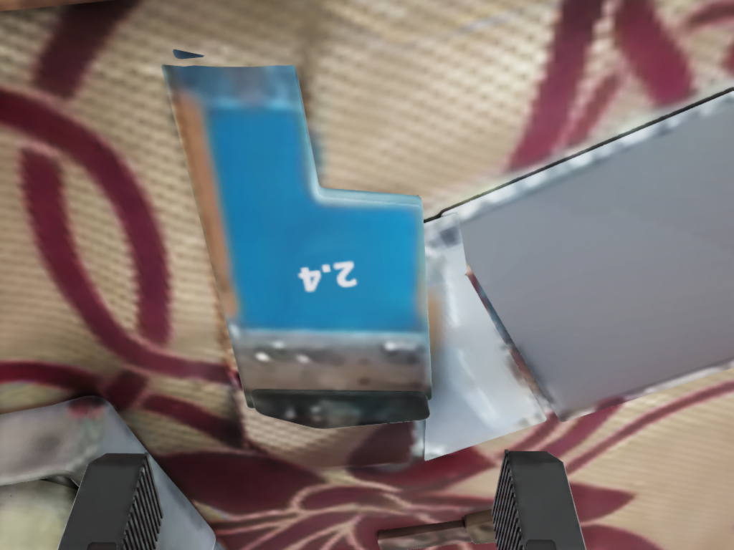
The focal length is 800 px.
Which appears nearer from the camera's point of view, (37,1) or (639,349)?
(37,1)

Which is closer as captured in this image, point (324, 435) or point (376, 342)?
point (376, 342)

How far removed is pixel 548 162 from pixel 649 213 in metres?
0.023

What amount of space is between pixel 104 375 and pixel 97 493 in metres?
0.065

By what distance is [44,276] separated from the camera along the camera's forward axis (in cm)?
15.7

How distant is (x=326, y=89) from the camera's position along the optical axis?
0.125 m

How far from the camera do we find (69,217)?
0.481ft

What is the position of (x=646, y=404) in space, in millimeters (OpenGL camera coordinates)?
(66, -31, -190)

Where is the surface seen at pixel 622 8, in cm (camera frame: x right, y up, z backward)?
(3.7, 3.9, -11.7)

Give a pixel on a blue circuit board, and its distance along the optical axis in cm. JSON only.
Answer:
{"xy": [305, 248], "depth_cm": 14.7}

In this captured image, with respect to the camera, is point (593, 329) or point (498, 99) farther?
point (593, 329)

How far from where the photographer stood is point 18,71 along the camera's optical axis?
0.123 metres

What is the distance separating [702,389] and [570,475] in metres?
0.041

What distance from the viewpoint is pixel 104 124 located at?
131 millimetres

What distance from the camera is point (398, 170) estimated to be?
138mm

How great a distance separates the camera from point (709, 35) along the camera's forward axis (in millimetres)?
122

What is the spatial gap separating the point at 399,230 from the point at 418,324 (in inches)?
0.98

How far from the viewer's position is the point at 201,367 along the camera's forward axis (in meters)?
0.176
